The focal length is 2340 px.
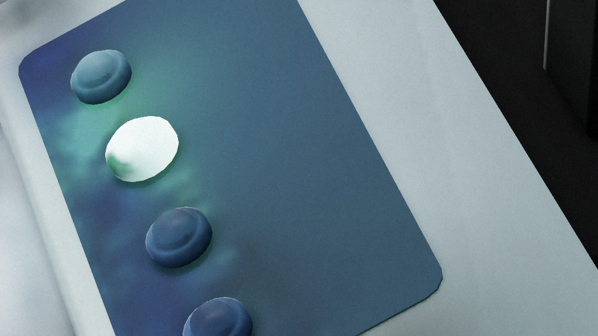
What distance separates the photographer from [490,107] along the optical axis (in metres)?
0.885

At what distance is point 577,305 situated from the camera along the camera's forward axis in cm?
80.9

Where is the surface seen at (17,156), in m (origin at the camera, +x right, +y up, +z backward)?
(-0.117, 0.005, -0.976)

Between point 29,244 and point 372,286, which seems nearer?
point 372,286

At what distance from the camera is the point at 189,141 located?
933mm

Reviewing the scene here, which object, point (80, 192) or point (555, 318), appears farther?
point (80, 192)

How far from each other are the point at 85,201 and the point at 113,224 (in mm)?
21

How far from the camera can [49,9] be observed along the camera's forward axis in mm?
1022

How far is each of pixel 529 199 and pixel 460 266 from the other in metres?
0.036

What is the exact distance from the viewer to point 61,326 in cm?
92.0

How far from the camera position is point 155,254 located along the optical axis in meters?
0.891

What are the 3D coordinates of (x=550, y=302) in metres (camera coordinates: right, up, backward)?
(0.088, -0.047, -0.814)

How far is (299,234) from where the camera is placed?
0.878 m

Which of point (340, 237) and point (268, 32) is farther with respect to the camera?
point (268, 32)

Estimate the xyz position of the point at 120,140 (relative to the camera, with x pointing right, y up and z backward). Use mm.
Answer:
(-71, 11, -933)

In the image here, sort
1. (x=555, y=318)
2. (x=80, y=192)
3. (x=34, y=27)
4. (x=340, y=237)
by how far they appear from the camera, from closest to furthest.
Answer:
1. (x=555, y=318)
2. (x=340, y=237)
3. (x=80, y=192)
4. (x=34, y=27)

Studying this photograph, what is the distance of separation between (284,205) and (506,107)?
0.146 meters

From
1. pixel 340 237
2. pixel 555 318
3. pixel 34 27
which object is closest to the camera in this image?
pixel 555 318

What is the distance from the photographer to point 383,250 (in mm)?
857

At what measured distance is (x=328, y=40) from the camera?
3.091 feet

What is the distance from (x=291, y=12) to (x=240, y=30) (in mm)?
23

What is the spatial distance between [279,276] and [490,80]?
0.185 meters
